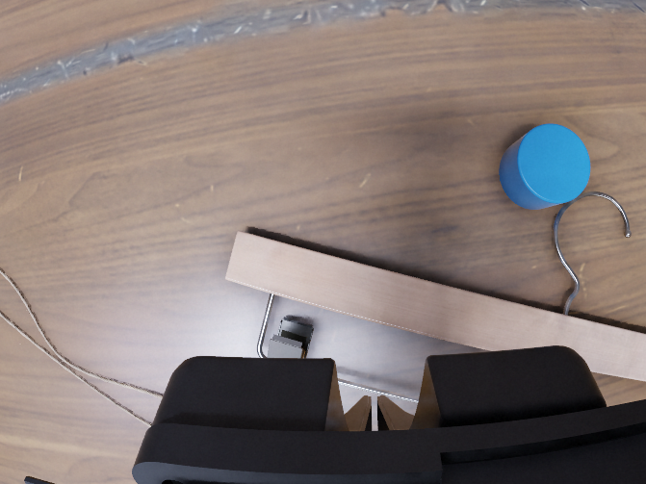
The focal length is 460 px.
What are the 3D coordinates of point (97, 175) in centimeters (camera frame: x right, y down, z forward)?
(-13.7, -3.8, 25.3)

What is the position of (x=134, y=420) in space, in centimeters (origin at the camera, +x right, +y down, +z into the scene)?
(-11.5, 10.7, 24.7)

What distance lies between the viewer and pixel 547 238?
0.229 m

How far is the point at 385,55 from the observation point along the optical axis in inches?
9.44

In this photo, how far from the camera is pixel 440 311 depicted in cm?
21.8

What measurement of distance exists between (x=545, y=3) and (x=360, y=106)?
0.137m

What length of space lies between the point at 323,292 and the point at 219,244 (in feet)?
0.213

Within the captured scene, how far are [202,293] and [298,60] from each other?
0.140 metres

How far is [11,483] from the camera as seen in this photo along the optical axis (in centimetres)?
25.5

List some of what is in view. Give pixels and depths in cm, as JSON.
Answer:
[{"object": "blue cylinder", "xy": [545, 178], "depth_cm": 19.8}]

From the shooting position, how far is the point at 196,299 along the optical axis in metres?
0.245

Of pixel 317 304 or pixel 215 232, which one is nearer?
pixel 317 304

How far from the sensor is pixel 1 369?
0.257 m

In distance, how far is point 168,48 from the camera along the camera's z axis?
0.252m

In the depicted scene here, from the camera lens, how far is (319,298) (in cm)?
22.3

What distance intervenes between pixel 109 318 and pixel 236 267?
0.092 metres

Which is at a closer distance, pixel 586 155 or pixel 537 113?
pixel 586 155

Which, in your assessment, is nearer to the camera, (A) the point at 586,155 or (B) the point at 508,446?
(B) the point at 508,446
